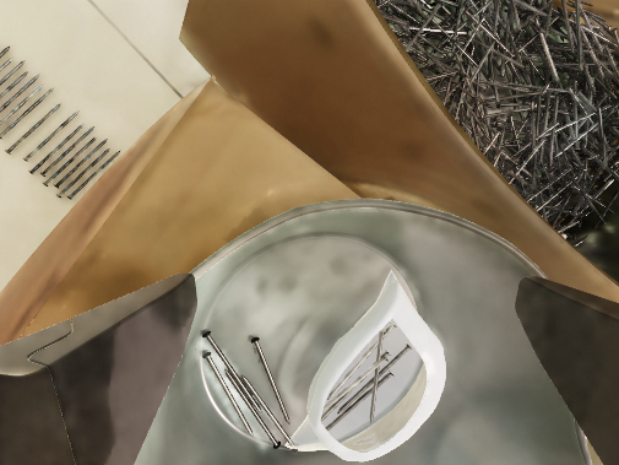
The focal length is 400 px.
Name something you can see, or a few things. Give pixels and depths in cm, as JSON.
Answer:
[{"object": "loose nail", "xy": [273, 385], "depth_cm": 28.1}]

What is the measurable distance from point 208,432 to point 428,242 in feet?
0.63

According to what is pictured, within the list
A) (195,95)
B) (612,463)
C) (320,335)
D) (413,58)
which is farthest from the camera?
(413,58)

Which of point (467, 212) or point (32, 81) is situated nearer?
point (467, 212)

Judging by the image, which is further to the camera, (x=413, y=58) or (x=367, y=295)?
(x=413, y=58)

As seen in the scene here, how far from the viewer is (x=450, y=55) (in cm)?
40.6

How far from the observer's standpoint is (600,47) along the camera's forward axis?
0.40 m

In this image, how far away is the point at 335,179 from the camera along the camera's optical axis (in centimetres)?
27.0

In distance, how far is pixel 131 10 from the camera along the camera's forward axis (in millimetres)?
408

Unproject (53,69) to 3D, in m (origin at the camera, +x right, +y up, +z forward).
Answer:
(-0.260, 0.166, 0.403)

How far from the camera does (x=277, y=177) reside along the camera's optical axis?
261 mm

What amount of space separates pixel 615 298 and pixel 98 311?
13.50 inches

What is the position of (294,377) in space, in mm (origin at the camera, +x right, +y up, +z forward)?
(-11, -105, 288)

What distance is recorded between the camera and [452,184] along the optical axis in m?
0.27

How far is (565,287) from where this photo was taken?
9.3 cm

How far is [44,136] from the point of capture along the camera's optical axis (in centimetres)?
41.2

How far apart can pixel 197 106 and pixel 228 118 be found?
19 millimetres

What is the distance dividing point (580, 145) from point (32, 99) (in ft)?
1.90
